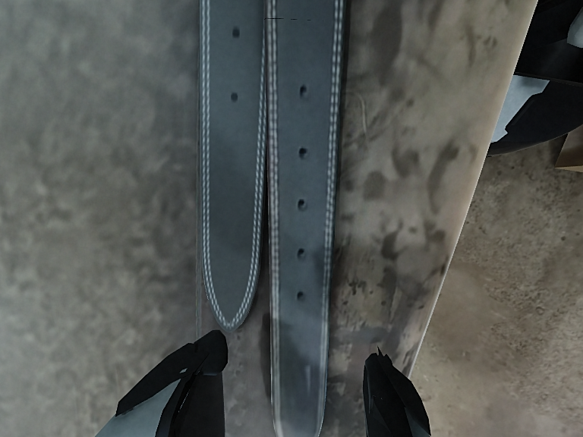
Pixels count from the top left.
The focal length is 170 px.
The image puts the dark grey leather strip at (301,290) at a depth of 3.7 inches.
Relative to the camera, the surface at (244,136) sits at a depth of 3.3 inches.
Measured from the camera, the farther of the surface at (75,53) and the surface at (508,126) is the surface at (508,126).
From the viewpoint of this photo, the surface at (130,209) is 3.9 inches away.
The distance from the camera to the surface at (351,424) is 4.5 inches.
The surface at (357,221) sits 3.6 inches from the camera.
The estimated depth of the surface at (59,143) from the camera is 3.7 inches.
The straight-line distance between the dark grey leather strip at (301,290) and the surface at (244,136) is 3.4 inches.
